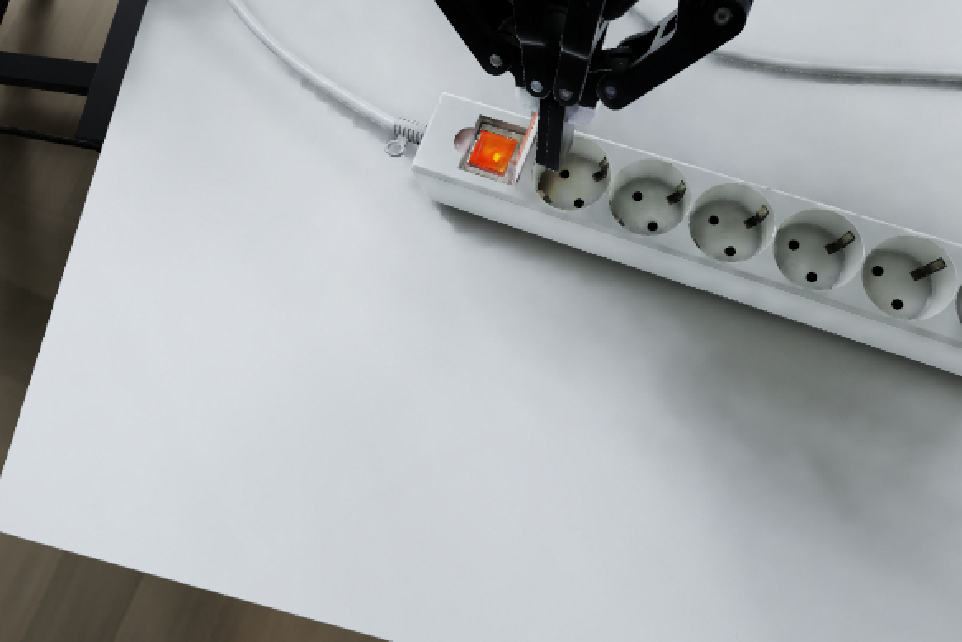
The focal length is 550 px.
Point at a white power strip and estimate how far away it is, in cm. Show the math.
Pixel: (485, 177)
Opposite edges: (709, 291), (743, 179)
Size in the image = √((743 − 709)² + (291 − 179)²) = 117 px
Real size ≈ 5.9 cm
Distance = focal length × real size / size in the image = 550 × 5.9 / 117 = 27.7 cm
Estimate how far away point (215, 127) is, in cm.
36.1
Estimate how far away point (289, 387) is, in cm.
32.9
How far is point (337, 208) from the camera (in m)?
0.342
